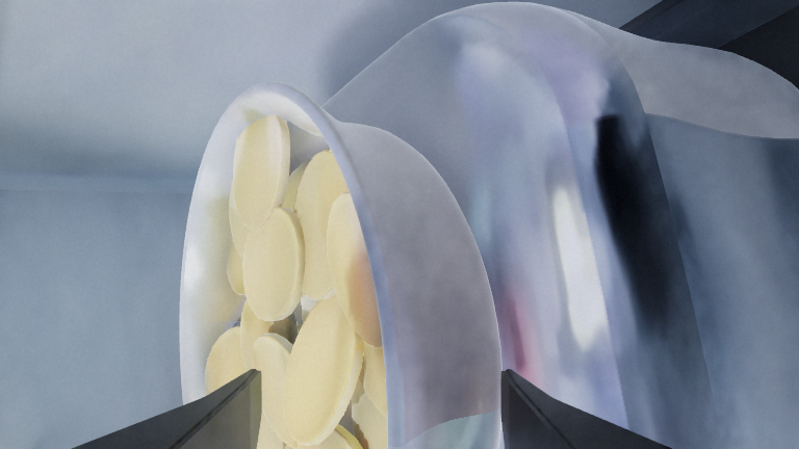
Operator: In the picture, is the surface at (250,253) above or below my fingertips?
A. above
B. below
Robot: A
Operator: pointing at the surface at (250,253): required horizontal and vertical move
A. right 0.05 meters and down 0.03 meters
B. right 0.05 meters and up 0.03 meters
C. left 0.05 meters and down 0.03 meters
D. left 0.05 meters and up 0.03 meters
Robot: D
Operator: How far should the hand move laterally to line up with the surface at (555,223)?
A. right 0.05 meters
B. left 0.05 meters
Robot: A
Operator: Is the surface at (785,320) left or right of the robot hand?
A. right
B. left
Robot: A
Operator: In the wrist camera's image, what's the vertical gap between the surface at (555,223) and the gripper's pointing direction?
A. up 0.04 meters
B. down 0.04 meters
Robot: A
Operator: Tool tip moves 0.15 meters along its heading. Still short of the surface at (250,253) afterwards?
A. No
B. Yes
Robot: A
